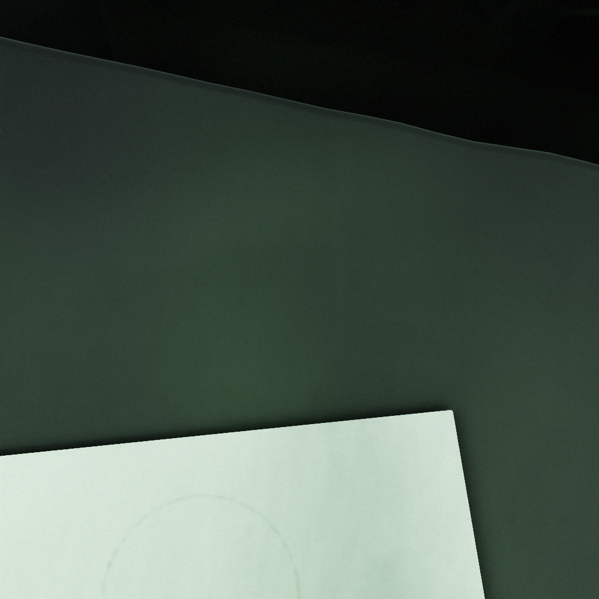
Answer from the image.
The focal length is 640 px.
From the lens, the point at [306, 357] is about 9.0 inches away.
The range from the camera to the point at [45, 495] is 8.2 inches.
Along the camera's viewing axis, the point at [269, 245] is 9.4 inches out.
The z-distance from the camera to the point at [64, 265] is 9.3 inches.
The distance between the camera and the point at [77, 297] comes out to 9.2 inches.
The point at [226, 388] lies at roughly 8.9 inches from the camera.
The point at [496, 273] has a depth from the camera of 9.3 inches.
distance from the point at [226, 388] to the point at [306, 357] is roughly 1.2 inches
